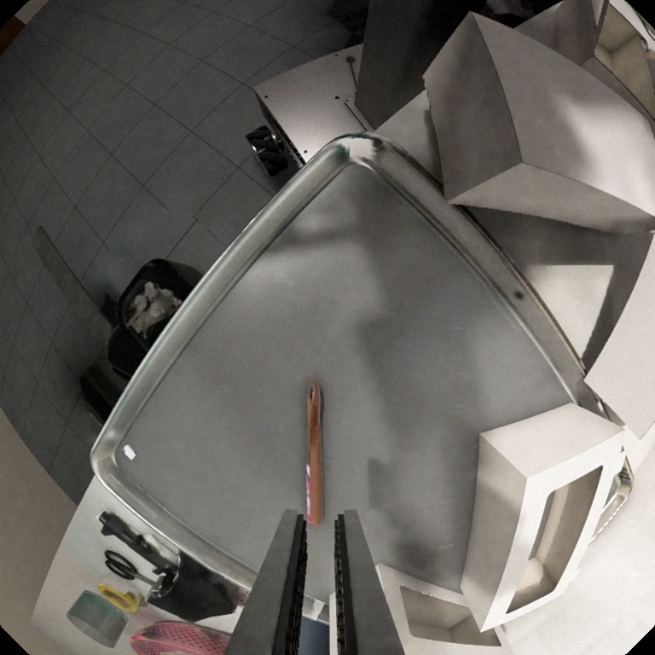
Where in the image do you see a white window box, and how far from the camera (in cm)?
[541,458], 18.0 cm

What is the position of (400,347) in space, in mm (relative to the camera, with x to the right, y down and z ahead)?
(57, 16, 235)

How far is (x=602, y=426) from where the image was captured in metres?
0.18

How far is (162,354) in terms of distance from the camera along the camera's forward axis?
0.22m

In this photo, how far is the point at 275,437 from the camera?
0.24 m

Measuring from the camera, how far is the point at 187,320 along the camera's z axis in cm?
21.8

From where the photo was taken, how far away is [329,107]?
692 mm

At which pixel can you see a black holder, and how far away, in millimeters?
[202, 586], 235 millimeters

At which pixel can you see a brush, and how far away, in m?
[312,512], 0.239 m

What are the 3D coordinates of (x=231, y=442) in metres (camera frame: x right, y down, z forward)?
(-0.083, 0.099, 0.242)

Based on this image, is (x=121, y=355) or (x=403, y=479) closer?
(x=403, y=479)

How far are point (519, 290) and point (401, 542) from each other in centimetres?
27.2

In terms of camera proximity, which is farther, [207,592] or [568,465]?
[207,592]

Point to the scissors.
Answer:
(129, 573)

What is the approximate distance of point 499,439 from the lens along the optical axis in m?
0.23

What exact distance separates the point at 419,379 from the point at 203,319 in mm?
180

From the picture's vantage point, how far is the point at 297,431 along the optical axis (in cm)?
24.1

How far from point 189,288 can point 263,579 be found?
36.24 inches

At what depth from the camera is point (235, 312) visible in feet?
0.75

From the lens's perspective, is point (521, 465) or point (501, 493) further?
point (501, 493)

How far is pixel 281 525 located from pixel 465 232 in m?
0.23
